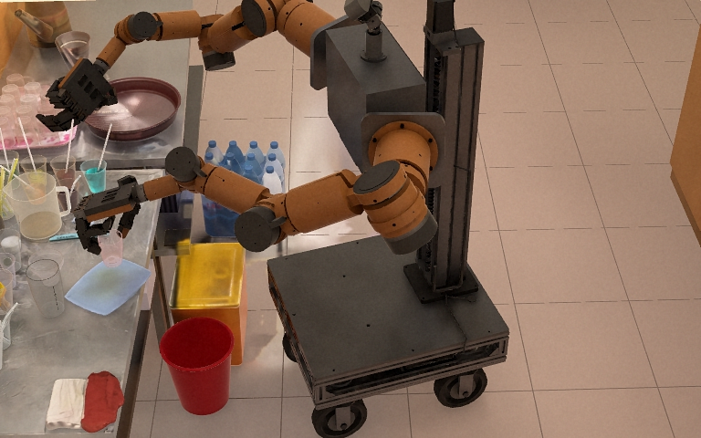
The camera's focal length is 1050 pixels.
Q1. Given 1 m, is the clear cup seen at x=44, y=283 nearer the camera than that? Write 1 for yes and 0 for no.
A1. 0

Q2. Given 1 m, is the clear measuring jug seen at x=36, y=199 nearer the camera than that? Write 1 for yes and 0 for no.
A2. 0

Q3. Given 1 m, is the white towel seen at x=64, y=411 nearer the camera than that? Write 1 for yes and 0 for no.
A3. 0

